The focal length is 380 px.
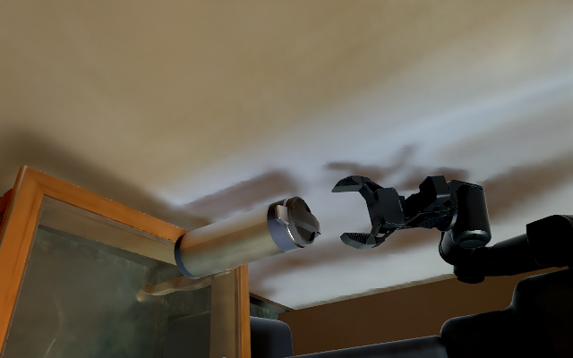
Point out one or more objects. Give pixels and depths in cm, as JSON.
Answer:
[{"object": "steel pitcher", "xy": [215, 240], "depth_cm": 78.3}]

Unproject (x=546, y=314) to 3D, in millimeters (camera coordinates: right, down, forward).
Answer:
(464, 242, 675)

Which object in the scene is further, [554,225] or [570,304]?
[554,225]

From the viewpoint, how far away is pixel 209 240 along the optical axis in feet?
2.593

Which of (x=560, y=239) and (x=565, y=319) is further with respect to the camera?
(x=560, y=239)

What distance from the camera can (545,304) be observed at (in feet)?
2.232

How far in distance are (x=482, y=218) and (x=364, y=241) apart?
0.264 meters

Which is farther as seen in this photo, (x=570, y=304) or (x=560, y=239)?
(x=560, y=239)

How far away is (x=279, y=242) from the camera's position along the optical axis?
725 millimetres

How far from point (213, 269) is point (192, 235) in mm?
88

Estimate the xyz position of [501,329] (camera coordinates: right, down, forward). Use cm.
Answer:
(41.1, 28.8, 72.2)

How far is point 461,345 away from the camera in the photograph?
0.753 meters

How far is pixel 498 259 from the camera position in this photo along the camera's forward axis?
915mm

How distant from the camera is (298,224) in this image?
0.723 metres

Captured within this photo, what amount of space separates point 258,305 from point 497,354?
1116 mm

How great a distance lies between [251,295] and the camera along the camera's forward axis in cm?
155.7

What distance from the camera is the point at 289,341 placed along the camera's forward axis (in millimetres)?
1333

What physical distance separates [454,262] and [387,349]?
0.938 ft
